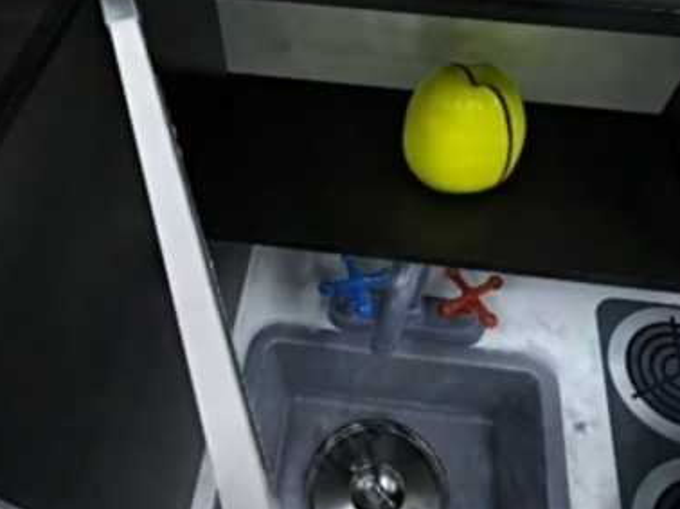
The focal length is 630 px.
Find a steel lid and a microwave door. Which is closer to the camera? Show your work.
Steel lid: at (366, 443), depth ≈ 53.7 cm
Microwave door: at (207, 340), depth ≈ 14.2 cm
Compare the depths: 14.2 < 53.7
Closer to the camera: microwave door
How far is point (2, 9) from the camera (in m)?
0.19
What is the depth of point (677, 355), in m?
0.52
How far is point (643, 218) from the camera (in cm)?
34.9
